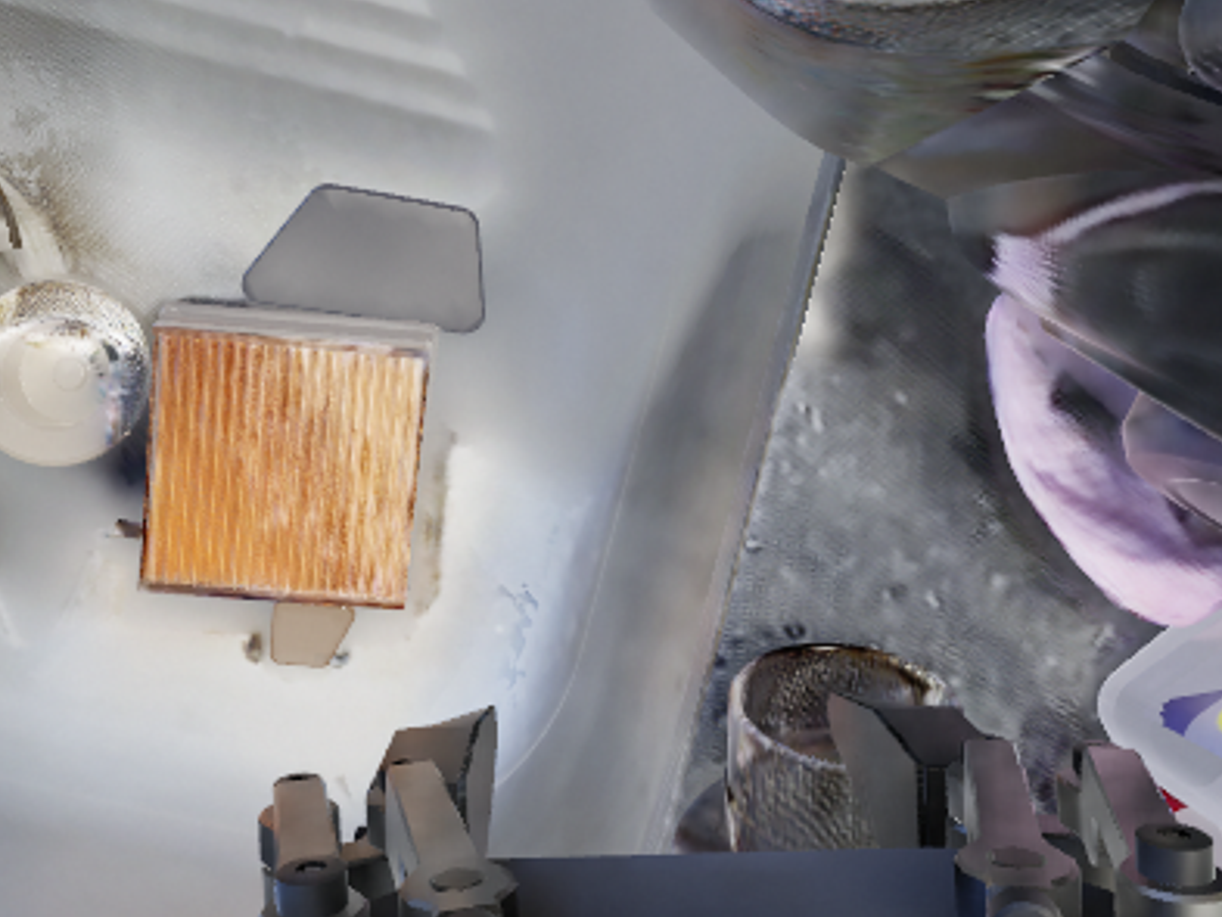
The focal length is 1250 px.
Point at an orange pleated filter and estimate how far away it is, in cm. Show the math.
Pixel: (272, 446)
Opposite edges: (241, 599), (356, 186)
Apparent span = √((356 − 241)² + (599 − 186)²) = 429 px
Real span ≈ 16.9 cm
Depth = focal length × real span / apparent span = 1250 × 16.9 / 429 = 49.2 cm
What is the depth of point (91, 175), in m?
0.532
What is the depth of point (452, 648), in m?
0.543
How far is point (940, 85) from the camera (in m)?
0.205
